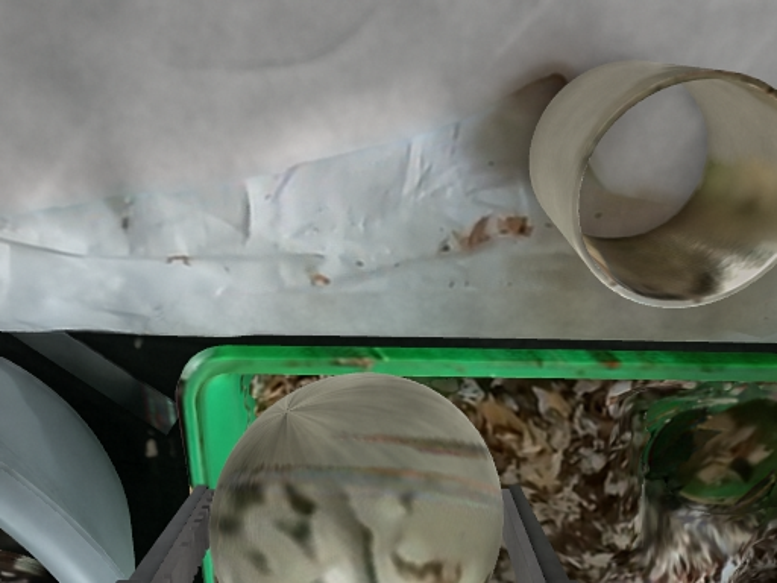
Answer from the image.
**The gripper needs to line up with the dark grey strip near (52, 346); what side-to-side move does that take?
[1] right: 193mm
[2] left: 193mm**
[2]

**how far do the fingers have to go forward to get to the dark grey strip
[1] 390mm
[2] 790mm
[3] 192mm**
[3]

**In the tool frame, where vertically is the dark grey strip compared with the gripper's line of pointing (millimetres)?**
Up: 2mm

